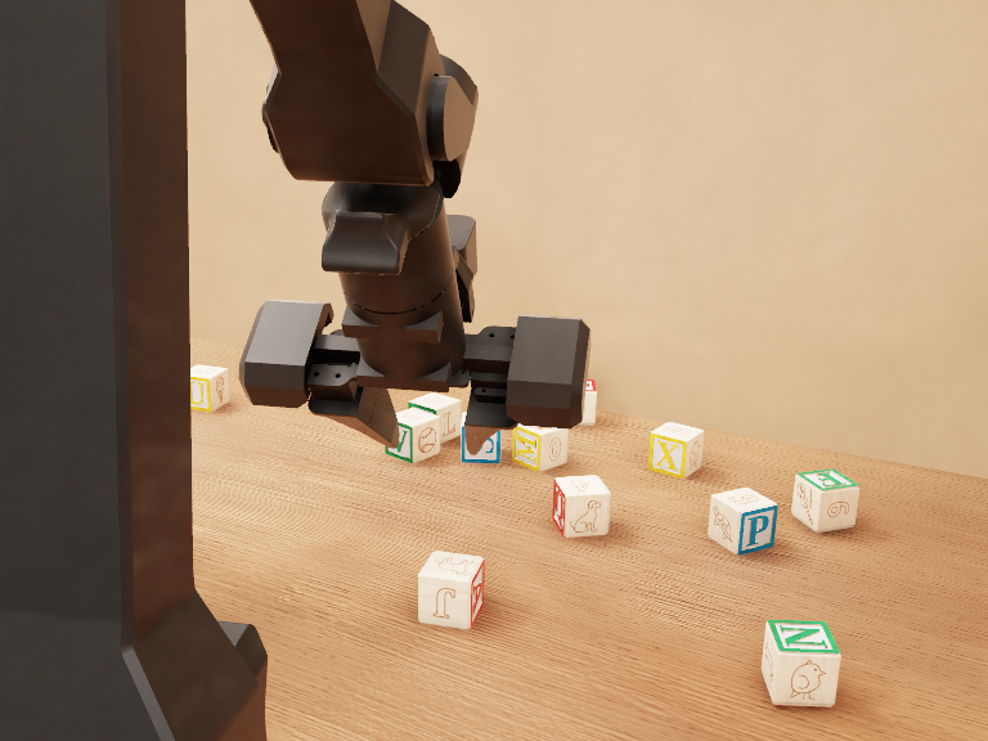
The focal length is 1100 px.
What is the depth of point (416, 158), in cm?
44.5
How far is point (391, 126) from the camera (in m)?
0.431
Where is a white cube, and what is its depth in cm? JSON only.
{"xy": [789, 645], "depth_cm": 52.2}
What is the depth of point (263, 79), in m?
0.985
